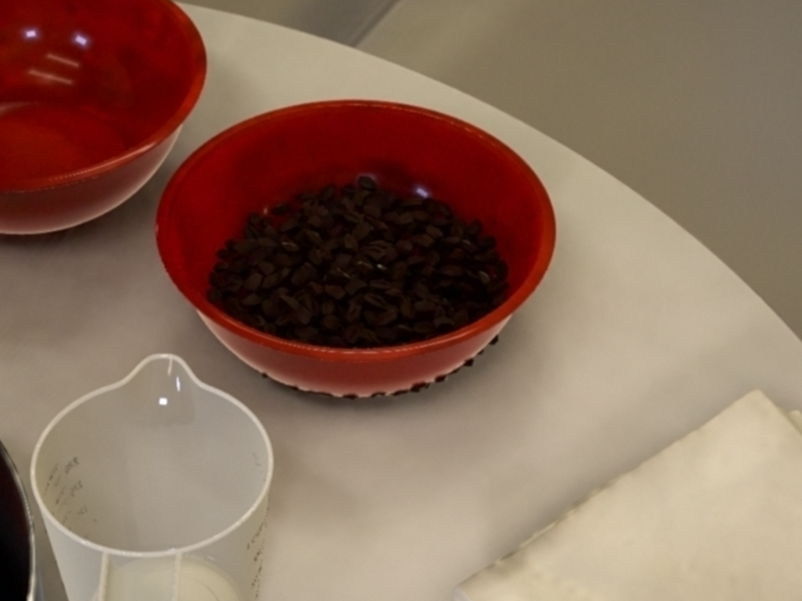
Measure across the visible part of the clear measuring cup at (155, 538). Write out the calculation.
Physical span: about 7.6 cm
Edge pixels: (59, 570), (267, 503)
Apparent span = sqrt((267 - 59)^2 + (570 - 503)^2) = 219 px
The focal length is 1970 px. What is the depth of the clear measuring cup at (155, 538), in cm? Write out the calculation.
Depth = focal length * physical span / apparent span = 1970 * 7.6 / 219 = 68.4 cm
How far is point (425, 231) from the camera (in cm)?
85.9
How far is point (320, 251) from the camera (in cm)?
83.5
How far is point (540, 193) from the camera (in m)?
0.810
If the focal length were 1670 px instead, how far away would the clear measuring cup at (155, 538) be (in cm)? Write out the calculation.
Depth = focal length * physical span / apparent span = 1670 * 7.6 / 219 = 58.0 cm
